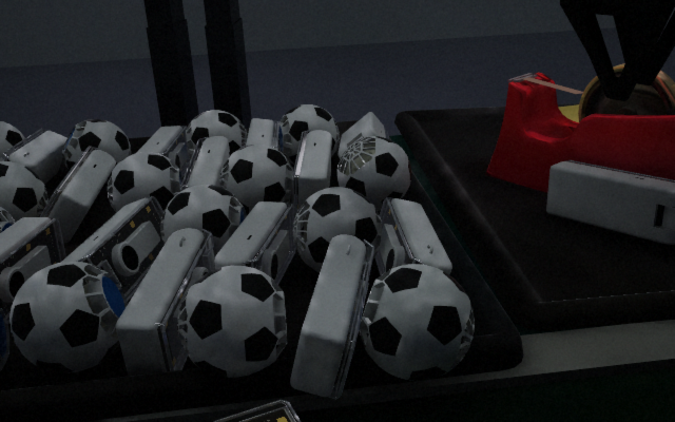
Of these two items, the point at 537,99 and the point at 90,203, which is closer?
the point at 90,203

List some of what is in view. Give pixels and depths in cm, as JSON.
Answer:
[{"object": "soccer ball gadget", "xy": [228, 329], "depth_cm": 34.6}]

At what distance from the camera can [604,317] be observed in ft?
1.368

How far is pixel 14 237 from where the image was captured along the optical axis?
0.454 m

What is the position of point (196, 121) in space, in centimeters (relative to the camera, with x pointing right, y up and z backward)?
(-13.9, 8.8, -64.8)

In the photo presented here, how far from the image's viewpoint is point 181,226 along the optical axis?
46.1 cm

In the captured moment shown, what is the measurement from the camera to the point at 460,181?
62.8cm

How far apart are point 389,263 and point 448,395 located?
0.313 feet

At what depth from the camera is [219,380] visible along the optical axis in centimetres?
36.2

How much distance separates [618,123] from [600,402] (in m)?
0.261

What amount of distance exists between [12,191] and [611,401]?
0.458m

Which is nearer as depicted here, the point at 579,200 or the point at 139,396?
the point at 139,396

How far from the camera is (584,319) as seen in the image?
41.6 cm

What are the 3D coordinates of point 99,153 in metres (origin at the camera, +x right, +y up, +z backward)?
(-0.220, 0.053, -0.608)

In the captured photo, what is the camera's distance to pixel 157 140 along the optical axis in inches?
24.81

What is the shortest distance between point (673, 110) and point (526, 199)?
13.7cm

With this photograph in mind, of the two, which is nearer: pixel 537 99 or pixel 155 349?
pixel 155 349

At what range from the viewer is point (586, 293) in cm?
44.6
